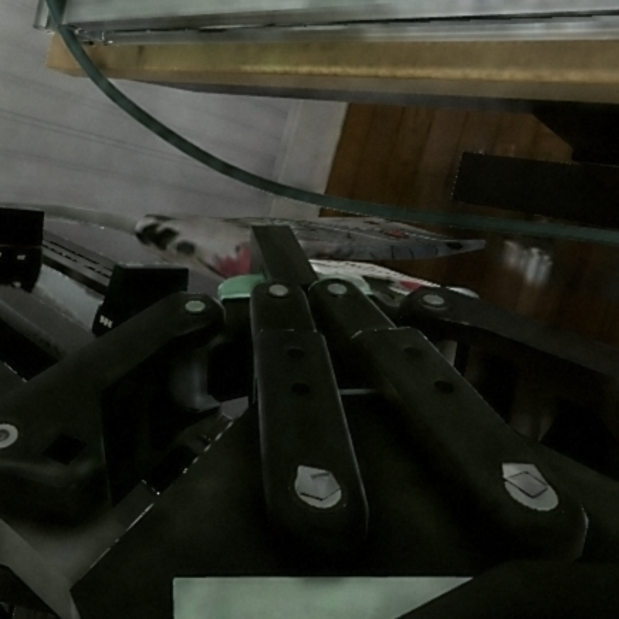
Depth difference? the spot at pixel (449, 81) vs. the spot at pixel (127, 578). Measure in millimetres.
139 millimetres
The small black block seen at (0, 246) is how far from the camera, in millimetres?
361 millimetres
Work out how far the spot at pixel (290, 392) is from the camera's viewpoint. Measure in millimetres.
91 millimetres
